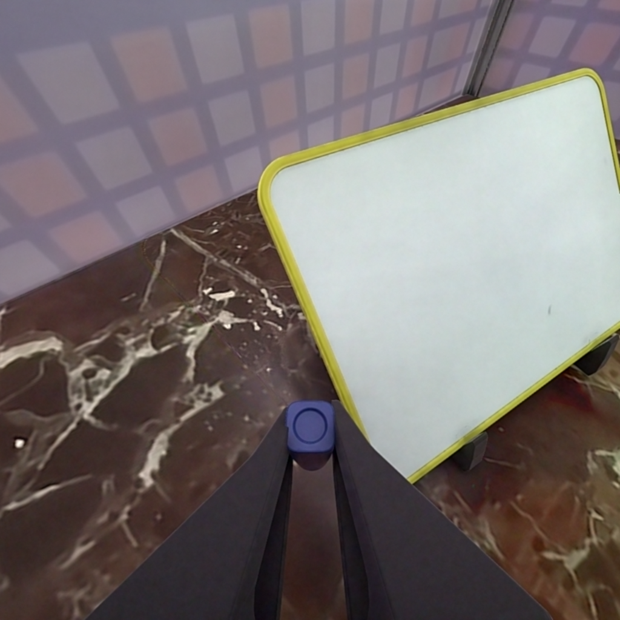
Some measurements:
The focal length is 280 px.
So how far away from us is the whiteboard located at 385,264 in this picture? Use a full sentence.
Relative to the camera, the whiteboard located at 385,264 sits at a depth of 0.171 m.
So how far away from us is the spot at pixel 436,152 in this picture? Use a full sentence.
Relative to the camera, the spot at pixel 436,152 sits at a depth of 0.179 m.
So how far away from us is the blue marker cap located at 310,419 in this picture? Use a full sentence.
Relative to the camera, the blue marker cap located at 310,419 sits at a depth of 0.092 m.
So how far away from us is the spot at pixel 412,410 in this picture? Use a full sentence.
Relative to the camera, the spot at pixel 412,410 sits at a depth of 0.181 m.
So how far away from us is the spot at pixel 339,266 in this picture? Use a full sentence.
Relative to the camera, the spot at pixel 339,266 sits at a depth of 0.161 m.
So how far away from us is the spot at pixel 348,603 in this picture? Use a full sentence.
Relative to the camera, the spot at pixel 348,603 sits at a depth of 0.072 m.
